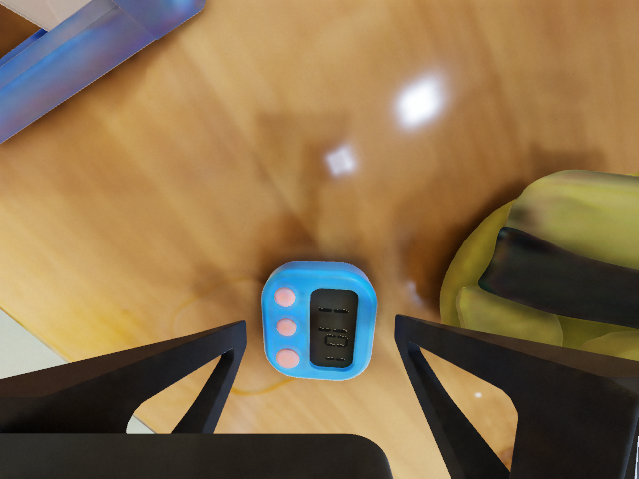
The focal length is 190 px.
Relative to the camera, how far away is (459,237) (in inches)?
4.11

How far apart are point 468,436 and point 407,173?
103mm

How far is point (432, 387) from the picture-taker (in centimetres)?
7.5

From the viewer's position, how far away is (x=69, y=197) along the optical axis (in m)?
0.10

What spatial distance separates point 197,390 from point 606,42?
0.28 m

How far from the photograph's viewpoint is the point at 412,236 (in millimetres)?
104

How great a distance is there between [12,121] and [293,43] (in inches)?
4.98

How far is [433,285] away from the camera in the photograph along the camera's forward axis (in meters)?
0.11

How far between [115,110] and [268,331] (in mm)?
128

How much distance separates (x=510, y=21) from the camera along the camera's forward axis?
0.08 m

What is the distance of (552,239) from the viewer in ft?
0.23

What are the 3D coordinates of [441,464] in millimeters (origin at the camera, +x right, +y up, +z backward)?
(98, -181, -155)

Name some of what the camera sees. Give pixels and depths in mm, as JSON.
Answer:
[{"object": "blue digital timer", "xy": [324, 313], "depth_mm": 101}]

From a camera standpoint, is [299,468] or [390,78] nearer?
[299,468]

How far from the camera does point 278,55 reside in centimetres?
8.3

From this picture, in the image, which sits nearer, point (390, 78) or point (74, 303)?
point (390, 78)

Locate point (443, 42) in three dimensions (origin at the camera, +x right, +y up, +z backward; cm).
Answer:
(5.3, 8.3, -8.2)

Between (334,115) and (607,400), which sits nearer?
(607,400)
